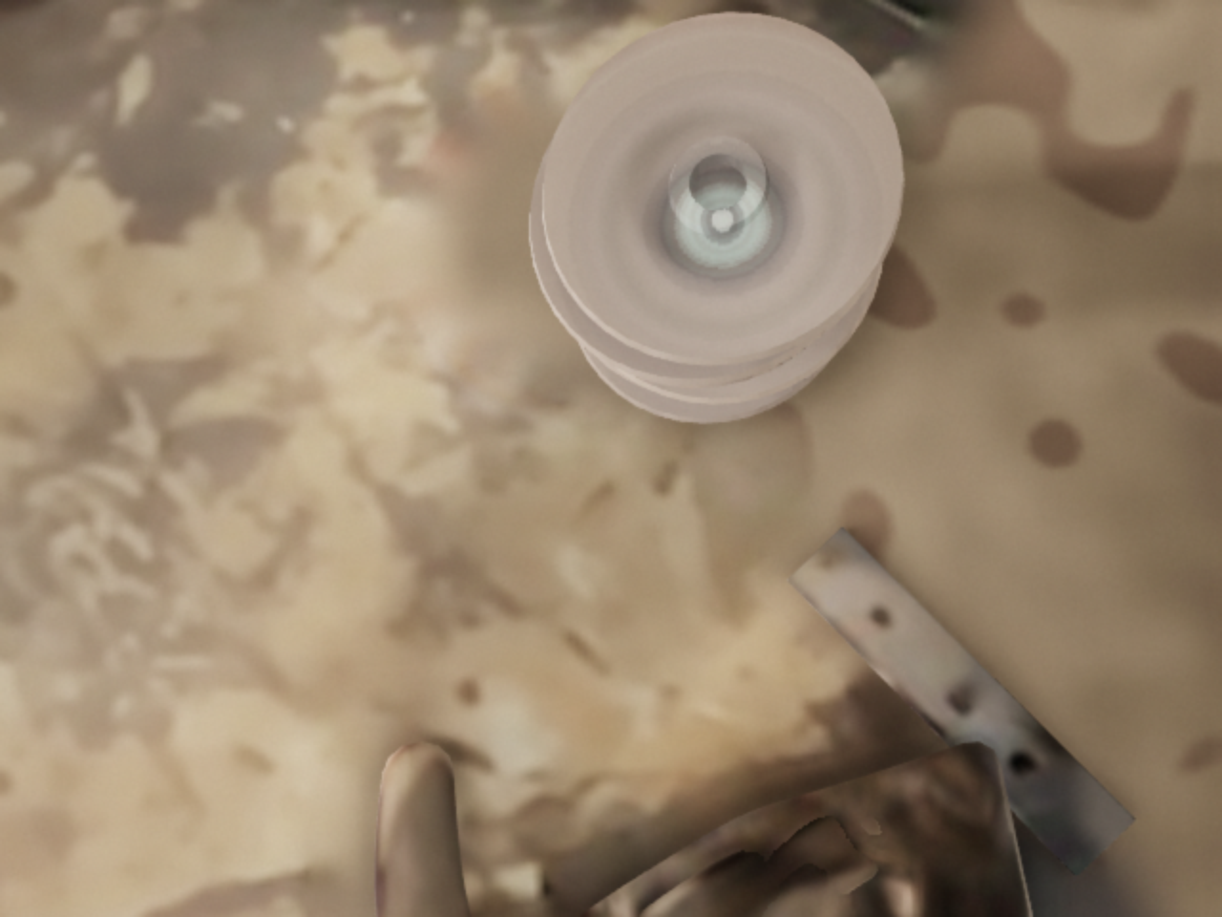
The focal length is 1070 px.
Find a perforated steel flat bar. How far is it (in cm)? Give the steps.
Position in the image: (1041, 803)
Edge pixels: (813, 555), (1106, 847)
Size in pixels = sqrt((1106 - 813)**2 + (847 - 555)**2) = 414 px
Real size ~ 12.7 cm
Distance = focal length * real size / size in pixels = 1070 * 12.7 / 414 = 32.8 cm
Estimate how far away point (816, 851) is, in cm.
32.7
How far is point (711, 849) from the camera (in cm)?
34.0
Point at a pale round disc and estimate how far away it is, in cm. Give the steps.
Position in the image: (703, 258)
Edge pixels: (542, 188), (903, 188)
Size in pixels = 903 - 542 = 361 px
Real size ~ 10.0 cm
Distance = focal length * real size / size in pixels = 1070 * 10.0 / 361 = 29.6 cm
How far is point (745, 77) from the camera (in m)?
0.301
